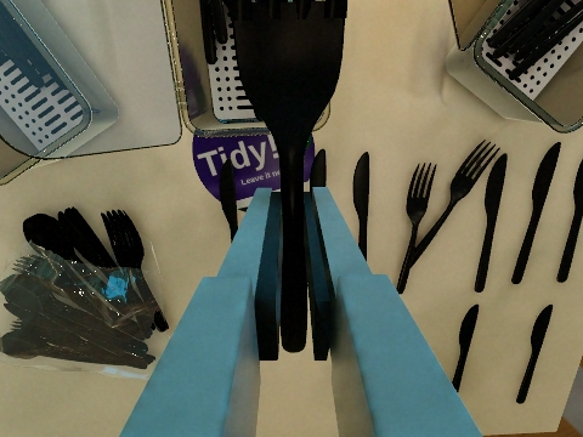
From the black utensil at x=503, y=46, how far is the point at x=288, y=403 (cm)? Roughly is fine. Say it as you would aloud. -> Forty-six centimetres.
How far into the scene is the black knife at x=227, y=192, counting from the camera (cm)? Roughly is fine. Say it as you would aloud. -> Thirty centimetres.
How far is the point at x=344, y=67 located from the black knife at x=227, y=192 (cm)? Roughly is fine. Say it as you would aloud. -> Sixteen centimetres.
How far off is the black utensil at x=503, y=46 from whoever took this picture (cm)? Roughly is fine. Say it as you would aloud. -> Twenty-six centimetres.
